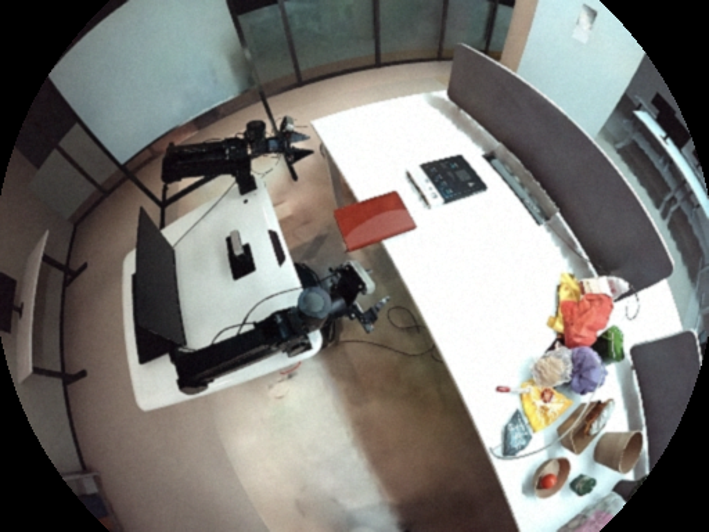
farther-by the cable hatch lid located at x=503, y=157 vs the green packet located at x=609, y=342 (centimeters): 39.3
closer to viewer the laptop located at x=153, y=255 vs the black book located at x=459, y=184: laptop
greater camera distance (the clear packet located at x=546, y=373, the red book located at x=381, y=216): red book
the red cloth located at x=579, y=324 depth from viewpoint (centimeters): 51.2
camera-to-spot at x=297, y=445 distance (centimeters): 113.1
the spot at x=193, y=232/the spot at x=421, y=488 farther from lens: spot at x=421, y=488
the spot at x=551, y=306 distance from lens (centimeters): 61.3
